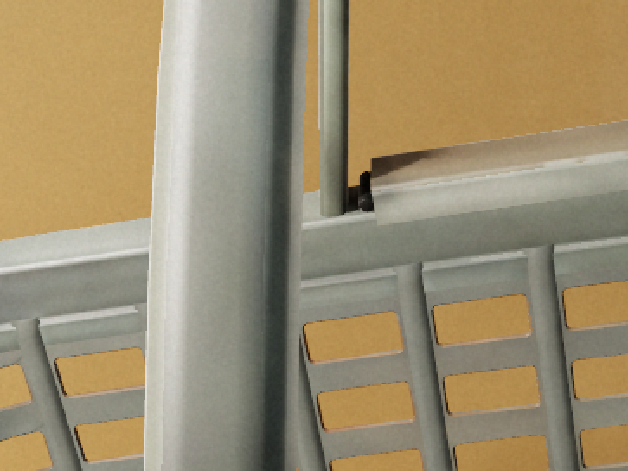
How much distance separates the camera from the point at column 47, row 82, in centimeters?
about 53.2 cm
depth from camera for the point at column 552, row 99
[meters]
about 0.536 m
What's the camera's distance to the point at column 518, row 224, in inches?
about 15.2 in
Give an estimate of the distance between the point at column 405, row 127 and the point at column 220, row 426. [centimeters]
about 47.1 cm
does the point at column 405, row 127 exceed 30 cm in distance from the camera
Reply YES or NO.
YES
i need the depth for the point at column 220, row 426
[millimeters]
about 75 mm
